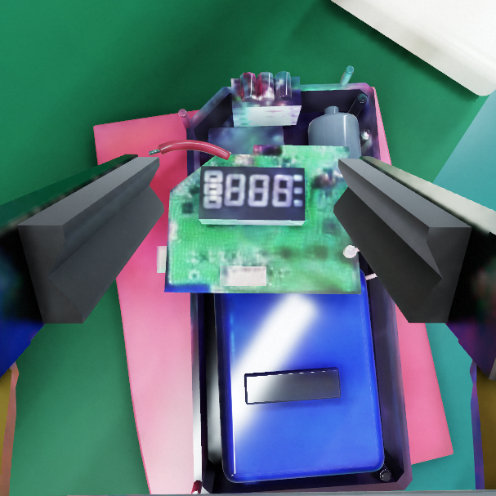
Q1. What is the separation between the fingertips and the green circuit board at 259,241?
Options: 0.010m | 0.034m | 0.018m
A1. 0.034m

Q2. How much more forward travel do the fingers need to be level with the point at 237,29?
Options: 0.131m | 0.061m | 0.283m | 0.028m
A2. 0.131m

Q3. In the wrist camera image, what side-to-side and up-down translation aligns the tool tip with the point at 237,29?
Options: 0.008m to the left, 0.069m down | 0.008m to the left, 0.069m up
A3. 0.008m to the left, 0.069m up

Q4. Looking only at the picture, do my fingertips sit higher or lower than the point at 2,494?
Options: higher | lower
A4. higher

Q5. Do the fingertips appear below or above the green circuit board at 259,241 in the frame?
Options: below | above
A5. above

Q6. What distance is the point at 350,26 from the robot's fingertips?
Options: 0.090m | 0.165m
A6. 0.165m

